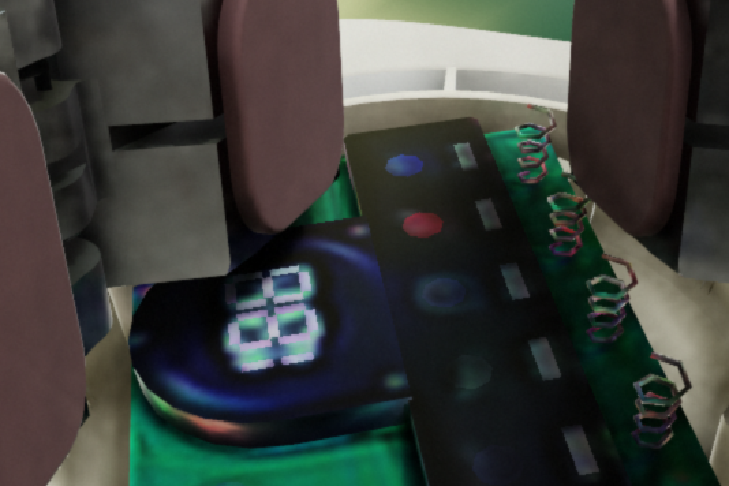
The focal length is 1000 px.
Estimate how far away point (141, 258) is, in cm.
10.9
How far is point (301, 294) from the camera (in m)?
0.131
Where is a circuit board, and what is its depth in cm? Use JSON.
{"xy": [301, 456], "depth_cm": 11.9}
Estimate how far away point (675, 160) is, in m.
0.109
